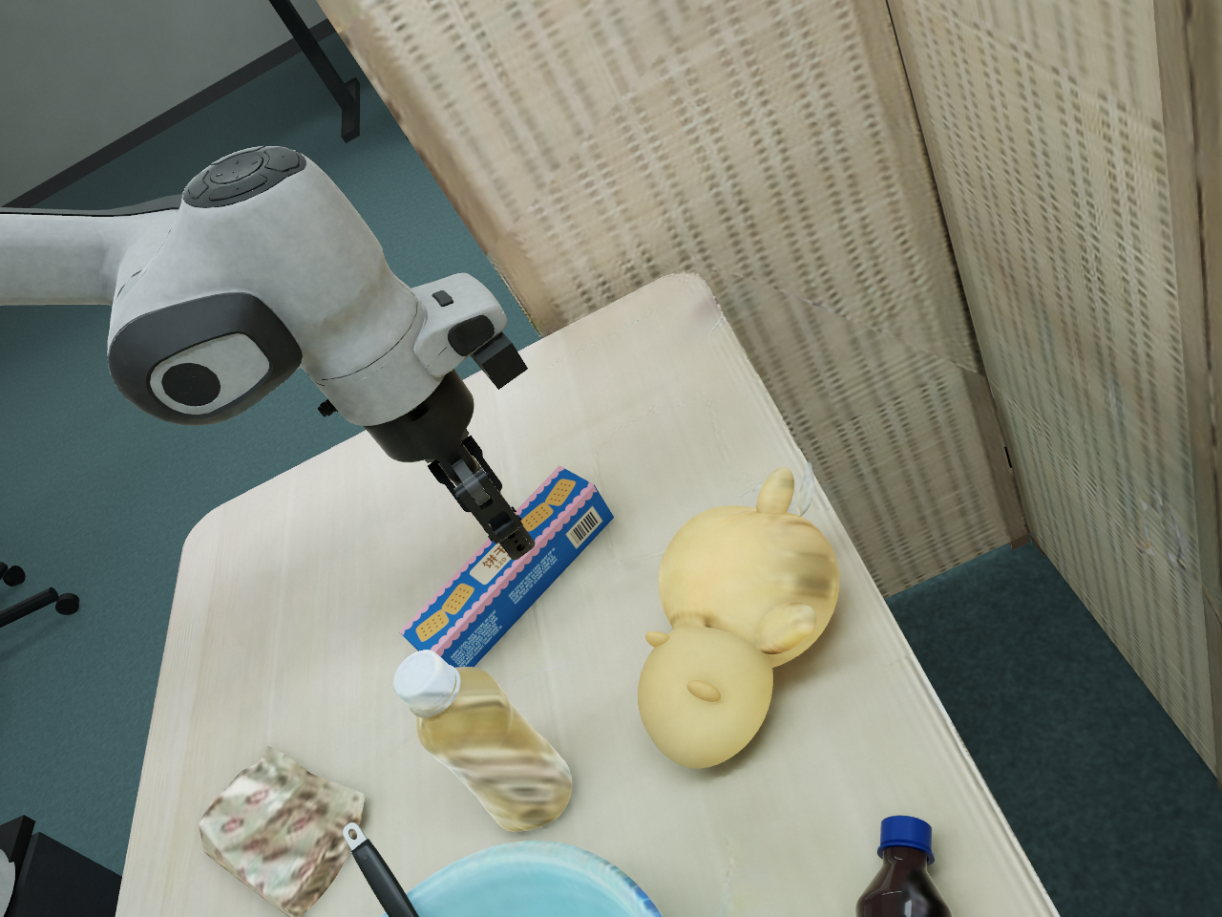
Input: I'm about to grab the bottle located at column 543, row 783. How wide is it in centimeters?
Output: 6.1 centimeters
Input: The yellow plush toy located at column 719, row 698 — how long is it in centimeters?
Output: 21.3 centimeters
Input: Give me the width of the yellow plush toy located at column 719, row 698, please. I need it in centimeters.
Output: 12.0 centimeters
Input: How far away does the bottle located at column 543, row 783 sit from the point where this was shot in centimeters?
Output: 73.0 centimeters
